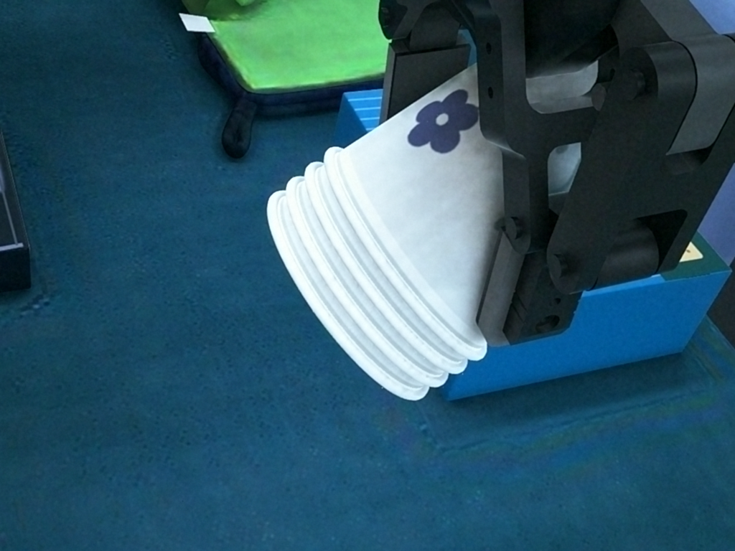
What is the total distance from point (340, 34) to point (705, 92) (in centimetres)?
48.5

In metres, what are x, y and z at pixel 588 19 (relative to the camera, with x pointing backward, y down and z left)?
(-0.182, -0.047, -0.040)

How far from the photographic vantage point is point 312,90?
1.903 ft

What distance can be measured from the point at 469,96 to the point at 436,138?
1.4 centimetres

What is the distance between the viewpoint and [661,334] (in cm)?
48.1

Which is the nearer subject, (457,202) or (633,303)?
(457,202)

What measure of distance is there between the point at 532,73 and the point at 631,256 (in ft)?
0.14

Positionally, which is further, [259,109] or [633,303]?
[259,109]

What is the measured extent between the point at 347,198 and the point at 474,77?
1.73 inches

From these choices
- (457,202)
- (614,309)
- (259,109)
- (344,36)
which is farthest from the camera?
(344,36)

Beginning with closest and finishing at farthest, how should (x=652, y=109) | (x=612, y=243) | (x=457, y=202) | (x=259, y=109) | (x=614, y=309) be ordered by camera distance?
1. (x=652, y=109)
2. (x=612, y=243)
3. (x=457, y=202)
4. (x=614, y=309)
5. (x=259, y=109)

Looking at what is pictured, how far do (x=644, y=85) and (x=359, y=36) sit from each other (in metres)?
0.49

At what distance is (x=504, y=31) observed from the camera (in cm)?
19.7

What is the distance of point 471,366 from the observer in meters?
0.44

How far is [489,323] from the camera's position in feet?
0.81

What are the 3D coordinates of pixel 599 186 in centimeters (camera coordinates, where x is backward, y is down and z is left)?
(-18.3, -1.6, -4.2)

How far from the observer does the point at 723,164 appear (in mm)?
183

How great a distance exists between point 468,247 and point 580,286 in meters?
0.05

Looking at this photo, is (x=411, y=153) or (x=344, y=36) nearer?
(x=411, y=153)

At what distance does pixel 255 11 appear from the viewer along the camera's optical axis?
2.068ft

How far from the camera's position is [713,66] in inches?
6.43

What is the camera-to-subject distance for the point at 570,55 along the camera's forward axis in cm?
20.3

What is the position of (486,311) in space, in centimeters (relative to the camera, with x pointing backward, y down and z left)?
(-24.6, 0.9, -2.9)
